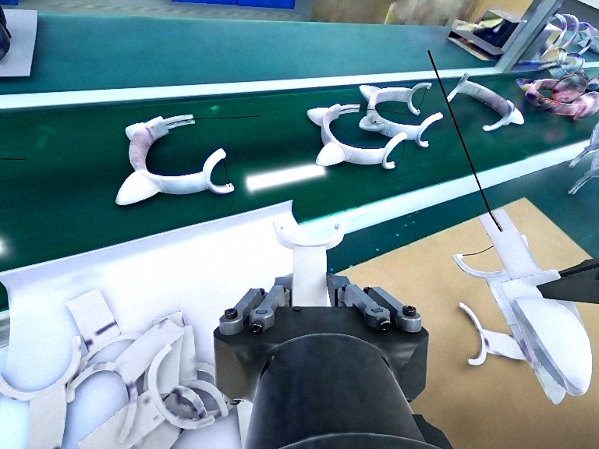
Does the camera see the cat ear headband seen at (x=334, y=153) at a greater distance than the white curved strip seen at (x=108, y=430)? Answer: yes
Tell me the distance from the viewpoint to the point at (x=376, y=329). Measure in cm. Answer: Its depth is about 11.8 centimeters.
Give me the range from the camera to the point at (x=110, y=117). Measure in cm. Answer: The depth is 45.0 centimeters.
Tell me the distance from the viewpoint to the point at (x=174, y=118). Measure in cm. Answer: I'd say 43.0 centimeters.
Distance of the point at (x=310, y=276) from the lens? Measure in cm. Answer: I'd estimate 22.8 centimeters.
